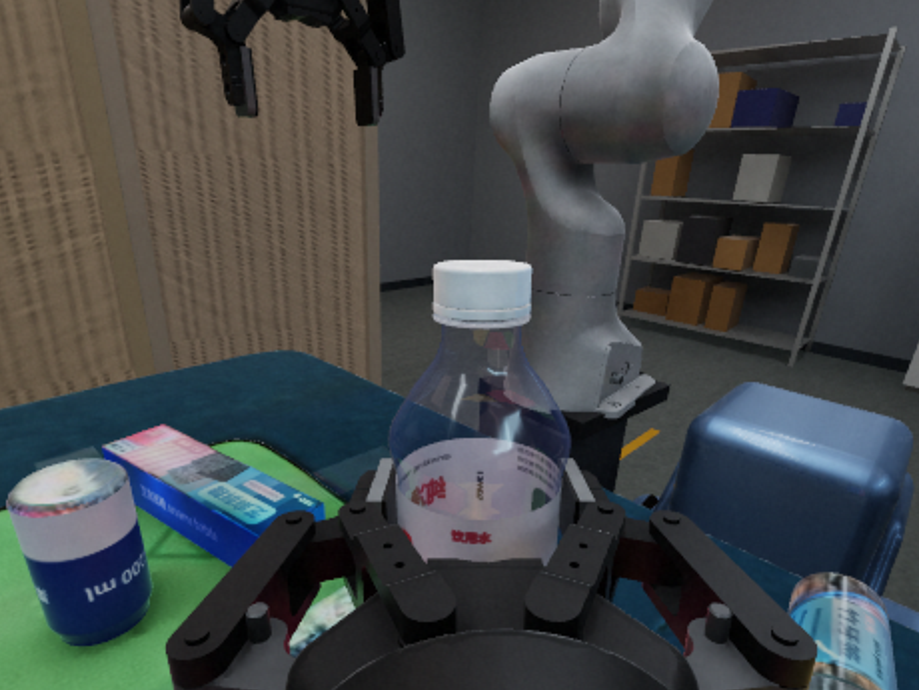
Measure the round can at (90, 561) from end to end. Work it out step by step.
Actual span ≈ 11.0 cm
Edges: (58, 464), (116, 637)
Span in the image = sqrt((116 - 58)^2 + (637 - 464)^2) = 182 px
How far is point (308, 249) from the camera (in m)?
1.169
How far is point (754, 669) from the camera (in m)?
0.111
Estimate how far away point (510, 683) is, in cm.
6.8
